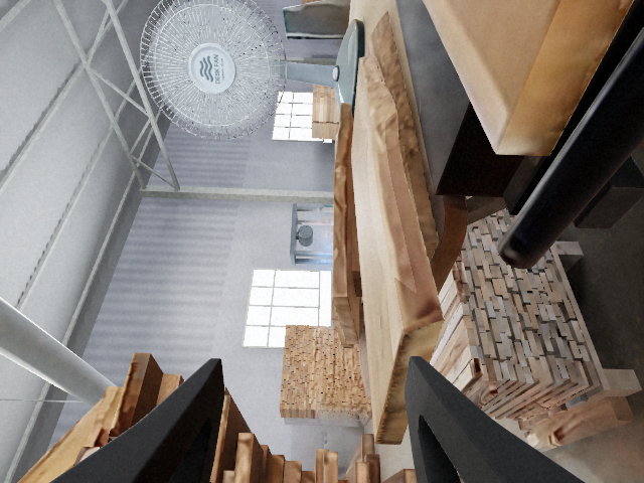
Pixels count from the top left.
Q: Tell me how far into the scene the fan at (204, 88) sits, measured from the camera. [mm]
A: 955 millimeters
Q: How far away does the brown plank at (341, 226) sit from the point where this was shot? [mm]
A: 622 millimeters
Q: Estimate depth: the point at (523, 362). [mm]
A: 1251 millimeters
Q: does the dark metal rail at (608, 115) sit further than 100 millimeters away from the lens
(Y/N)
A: Y
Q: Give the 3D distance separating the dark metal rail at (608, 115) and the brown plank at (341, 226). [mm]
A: 447 millimeters
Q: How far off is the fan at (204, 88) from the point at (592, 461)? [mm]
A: 1722 millimeters
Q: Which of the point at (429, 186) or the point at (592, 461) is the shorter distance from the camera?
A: the point at (429, 186)
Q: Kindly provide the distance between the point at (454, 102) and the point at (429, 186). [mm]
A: 106 millimeters
